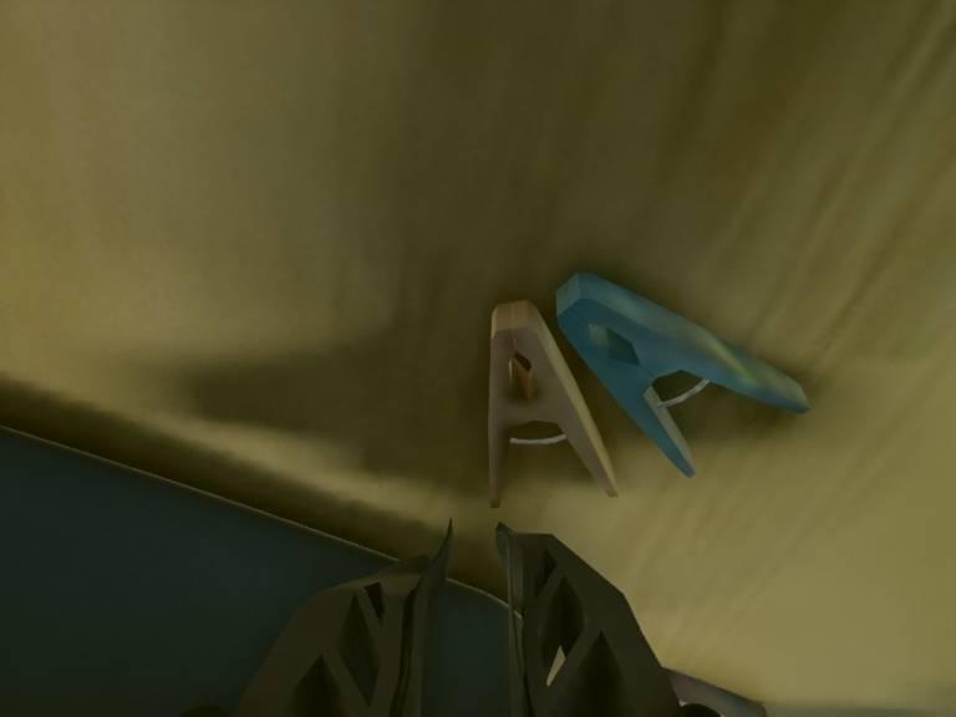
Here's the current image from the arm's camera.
Required end-effector translation to point x=497, y=410?
(A) right: 0.3 inches; up: 1.0 inches; forward: 0.2 inches
(B) right: 0.3 inches; down: 1.0 inches; forward: 0.2 inches
-> (A) right: 0.3 inches; up: 1.0 inches; forward: 0.2 inches
How much further along its pointing direction must the tool tip go to reach the level of point x=492, y=667 in inches?
-> 0.3 inches
how far in front of the tool tip is point x=447, y=593, along the approach
(A) 1.0 inches
(B) 2.1 inches
(C) 4.3 inches
(D) 8.9 inches
-> (A) 1.0 inches
Please report the left/right offset of point x=447, y=593 from the gripper. Measure in inches.
-> left: 0.2 inches
What is the two-direction offset between the gripper axis and point x=492, y=667?
(A) right: 0.2 inches; down: 2.2 inches
(B) right: 0.2 inches; up: 2.2 inches
-> (A) right: 0.2 inches; down: 2.2 inches
